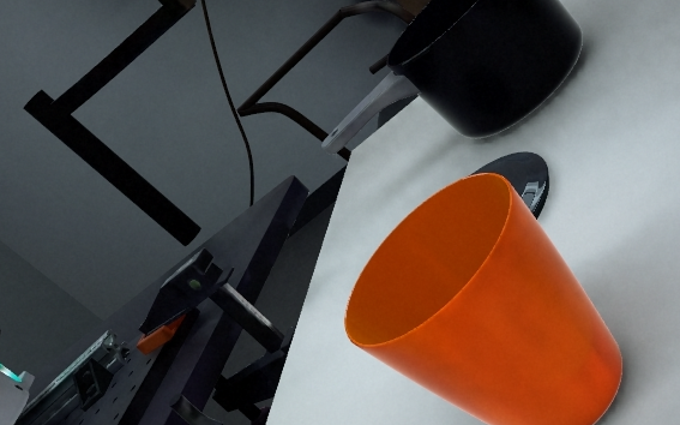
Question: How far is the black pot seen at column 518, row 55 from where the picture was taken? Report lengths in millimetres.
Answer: 472

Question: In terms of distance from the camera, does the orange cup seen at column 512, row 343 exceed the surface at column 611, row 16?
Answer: Nope

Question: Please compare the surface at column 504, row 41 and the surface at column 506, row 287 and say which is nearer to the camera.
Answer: surface at column 506, row 287

